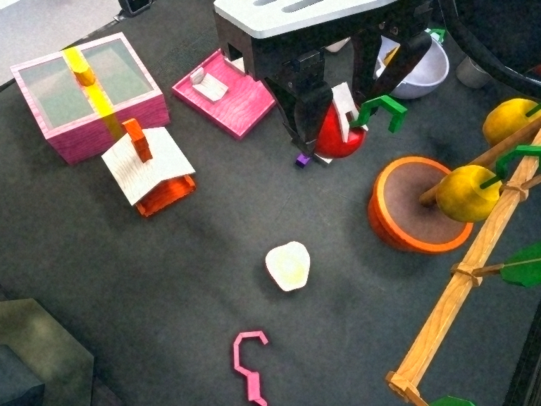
<question>Range to the yellow apple at pixel (x=480, y=193)? (in millimetres)</question>
<answer>Approximately 242 millimeters</answer>
<question>How far is the pink box lid at pixel (x=70, y=81) from me, looking through this camera? (in millimetres)</question>
<answer>Approximately 373 millimeters</answer>
<question>Can you tell how far the tree at pixel (x=408, y=380) is from the camera? (in millimetres)</question>
<answer>Approximately 140 millimeters</answer>
<question>The small house-shaped box at pixel (x=143, y=177) and the white forked block at pixel (x=345, y=100): which one is nearer to the camera?</question>
<answer>The white forked block</answer>
<question>How much distance separates the camera from the halved apple at pixel (x=296, y=266)? (in millimetres)</question>
<answer>Approximately 358 millimeters</answer>
